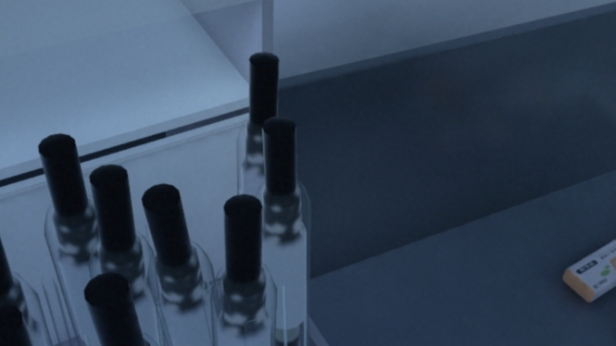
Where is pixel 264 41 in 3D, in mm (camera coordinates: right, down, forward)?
(-11, -32, 171)

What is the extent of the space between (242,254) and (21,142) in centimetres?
8.5

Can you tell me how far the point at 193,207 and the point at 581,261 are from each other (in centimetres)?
30.2

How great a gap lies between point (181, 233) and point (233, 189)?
0.296ft

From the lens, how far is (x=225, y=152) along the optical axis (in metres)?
0.19

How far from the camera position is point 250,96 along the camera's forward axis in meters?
0.13

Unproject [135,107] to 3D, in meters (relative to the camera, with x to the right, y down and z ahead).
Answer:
(-0.043, -0.016, 0.176)

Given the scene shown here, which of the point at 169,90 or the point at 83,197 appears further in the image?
the point at 169,90

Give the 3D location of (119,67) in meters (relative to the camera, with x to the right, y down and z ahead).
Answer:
(-0.051, -0.028, 0.189)

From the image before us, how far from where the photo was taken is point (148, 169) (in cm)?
17.6

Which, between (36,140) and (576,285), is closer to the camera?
(36,140)

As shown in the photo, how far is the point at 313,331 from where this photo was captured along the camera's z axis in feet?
0.66

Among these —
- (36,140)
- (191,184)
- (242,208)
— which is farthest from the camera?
(191,184)

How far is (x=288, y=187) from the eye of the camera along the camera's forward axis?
4.79 inches

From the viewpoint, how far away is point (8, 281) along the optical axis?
10.4cm

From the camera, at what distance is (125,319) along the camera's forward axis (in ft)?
0.29

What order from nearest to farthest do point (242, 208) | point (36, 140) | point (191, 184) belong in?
point (242, 208) → point (36, 140) → point (191, 184)

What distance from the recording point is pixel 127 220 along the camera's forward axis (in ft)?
0.35

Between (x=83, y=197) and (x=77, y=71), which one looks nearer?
(x=83, y=197)

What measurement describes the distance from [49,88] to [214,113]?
42 millimetres

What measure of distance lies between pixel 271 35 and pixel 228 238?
0.08 m

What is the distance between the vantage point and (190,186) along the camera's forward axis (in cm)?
18.7
